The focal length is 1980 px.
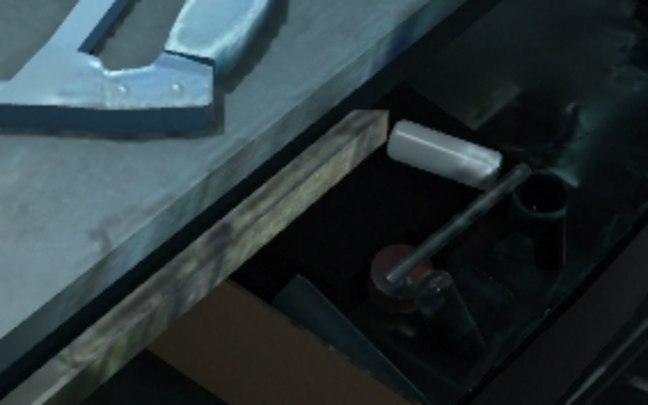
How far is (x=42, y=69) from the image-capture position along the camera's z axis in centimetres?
83.3

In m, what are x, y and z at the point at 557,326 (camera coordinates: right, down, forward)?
(0.169, 0.090, 1.443)

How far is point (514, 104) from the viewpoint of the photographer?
1568 millimetres

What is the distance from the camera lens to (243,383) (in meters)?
1.43

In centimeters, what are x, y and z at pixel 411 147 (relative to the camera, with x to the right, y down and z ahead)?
(6.4, -4.0, 145.1)

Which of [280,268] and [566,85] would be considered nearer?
[280,268]

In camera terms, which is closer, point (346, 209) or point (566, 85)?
point (346, 209)

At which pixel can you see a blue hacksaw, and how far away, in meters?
(113,101), 0.822 meters

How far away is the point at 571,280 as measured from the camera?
1462 millimetres

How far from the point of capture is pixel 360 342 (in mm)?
1389

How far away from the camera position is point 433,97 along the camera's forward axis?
62.05 inches

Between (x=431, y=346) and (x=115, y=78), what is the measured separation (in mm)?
628

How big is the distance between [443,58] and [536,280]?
0.23m

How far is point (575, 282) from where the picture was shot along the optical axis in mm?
1459

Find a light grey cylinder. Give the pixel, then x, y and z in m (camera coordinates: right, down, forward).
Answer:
(481,172), at (0.114, -0.022, 1.436)

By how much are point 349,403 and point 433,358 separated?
0.09 meters

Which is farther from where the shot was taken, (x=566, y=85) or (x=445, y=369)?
(x=566, y=85)

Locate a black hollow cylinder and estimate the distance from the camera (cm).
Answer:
(543,223), 142.0 cm

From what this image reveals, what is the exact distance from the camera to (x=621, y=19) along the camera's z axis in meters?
1.64

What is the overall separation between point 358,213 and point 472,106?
173 millimetres
